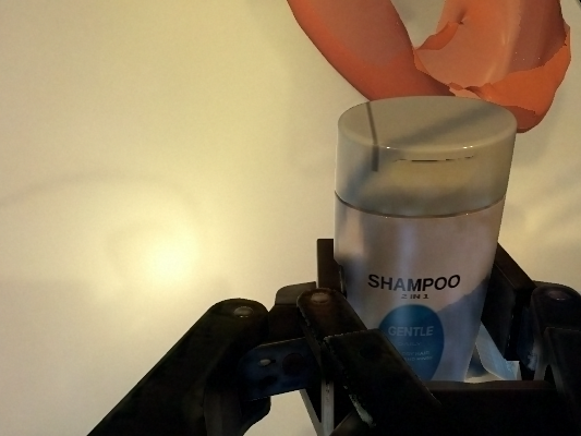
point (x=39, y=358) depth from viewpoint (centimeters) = 38.1
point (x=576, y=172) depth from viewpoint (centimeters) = 38.3
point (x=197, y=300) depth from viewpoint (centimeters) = 38.2
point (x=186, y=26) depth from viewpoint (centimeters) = 40.3
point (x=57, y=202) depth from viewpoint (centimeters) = 39.2
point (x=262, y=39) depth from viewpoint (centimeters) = 40.0
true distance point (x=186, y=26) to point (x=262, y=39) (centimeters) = 6.0
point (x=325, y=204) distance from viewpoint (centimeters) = 38.6
